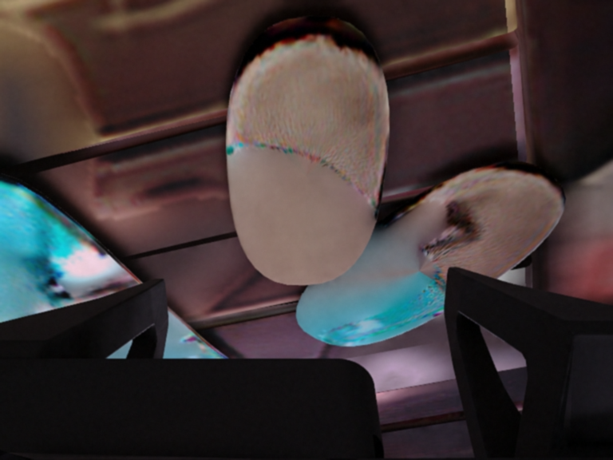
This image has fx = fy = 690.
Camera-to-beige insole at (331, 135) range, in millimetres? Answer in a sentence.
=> The beige insole at (331, 135) has a depth from the camera of 242mm.
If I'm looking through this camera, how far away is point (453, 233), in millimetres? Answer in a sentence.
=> Relative to the camera, point (453, 233) sits at a depth of 276mm.
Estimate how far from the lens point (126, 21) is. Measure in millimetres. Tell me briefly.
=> In this image, the depth of point (126, 21) is roughly 219mm.
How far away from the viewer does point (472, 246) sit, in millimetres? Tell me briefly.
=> The photo places point (472, 246) at a depth of 281mm.
